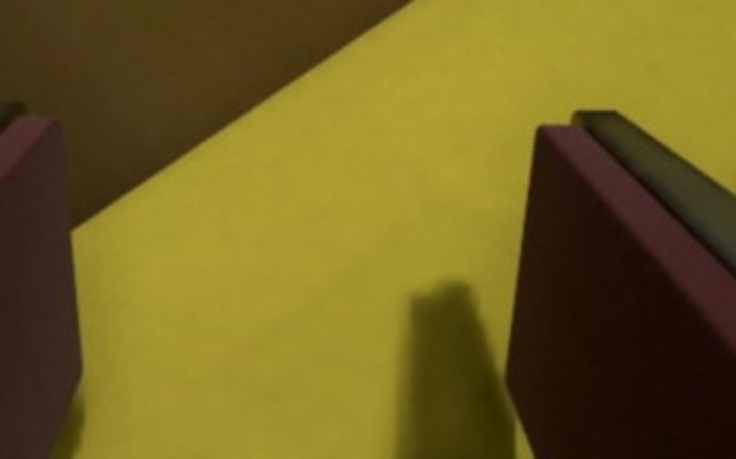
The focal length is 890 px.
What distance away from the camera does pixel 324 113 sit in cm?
10.8

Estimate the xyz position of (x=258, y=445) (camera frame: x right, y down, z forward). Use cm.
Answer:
(-1.1, 2.1, 8.8)

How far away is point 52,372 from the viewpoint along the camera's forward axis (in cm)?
6.5

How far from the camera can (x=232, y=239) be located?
9.9 centimetres

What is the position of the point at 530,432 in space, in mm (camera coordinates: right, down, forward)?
(12, 15, 69)

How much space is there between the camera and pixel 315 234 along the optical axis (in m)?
0.100

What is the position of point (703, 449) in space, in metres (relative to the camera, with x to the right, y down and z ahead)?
(0.015, 0.010, 0.041)

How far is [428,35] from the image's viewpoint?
11.6 cm

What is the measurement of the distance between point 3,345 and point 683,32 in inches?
3.80

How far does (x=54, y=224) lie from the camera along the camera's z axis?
0.212 ft

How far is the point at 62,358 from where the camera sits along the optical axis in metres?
0.068

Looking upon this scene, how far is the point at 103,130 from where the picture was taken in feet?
0.365

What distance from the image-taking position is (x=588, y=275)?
5.7 centimetres

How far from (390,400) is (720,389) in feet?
0.178
